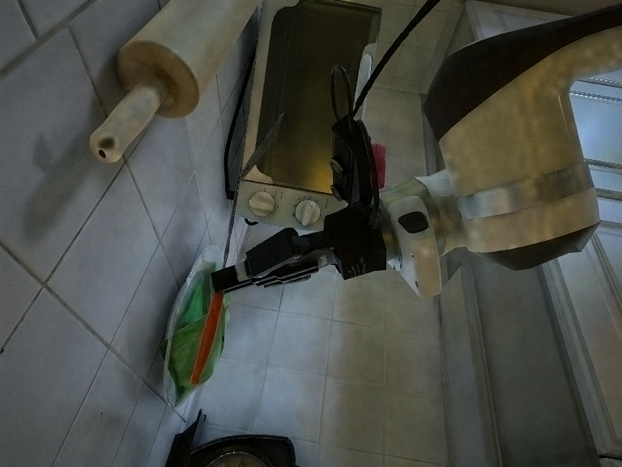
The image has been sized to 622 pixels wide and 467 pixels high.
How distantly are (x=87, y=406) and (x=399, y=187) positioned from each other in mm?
334

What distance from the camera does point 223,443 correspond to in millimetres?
559

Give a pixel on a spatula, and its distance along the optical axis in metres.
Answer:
(210, 322), 0.360 metres

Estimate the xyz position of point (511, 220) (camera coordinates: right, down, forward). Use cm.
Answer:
(14.7, -0.9, 26.6)

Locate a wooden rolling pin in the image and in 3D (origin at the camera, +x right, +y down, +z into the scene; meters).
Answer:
(168, 64), at (-0.096, -0.113, 0.243)

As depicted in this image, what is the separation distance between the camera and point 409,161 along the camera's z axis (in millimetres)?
1064

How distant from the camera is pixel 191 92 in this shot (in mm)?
257

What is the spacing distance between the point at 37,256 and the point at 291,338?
0.552 meters

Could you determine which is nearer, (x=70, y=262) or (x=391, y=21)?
(x=70, y=262)

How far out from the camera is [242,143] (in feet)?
2.178

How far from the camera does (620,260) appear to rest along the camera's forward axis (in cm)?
50.4

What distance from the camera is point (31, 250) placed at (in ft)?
0.668

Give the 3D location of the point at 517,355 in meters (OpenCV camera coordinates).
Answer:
(0.302, 0.178, 0.530)

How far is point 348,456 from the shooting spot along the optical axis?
1.977 ft

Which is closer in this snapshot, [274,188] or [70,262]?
[70,262]

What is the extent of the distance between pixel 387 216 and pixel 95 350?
275 mm

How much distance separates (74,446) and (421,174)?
96.4cm

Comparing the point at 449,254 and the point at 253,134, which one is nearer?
the point at 253,134

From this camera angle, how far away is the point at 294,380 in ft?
2.182
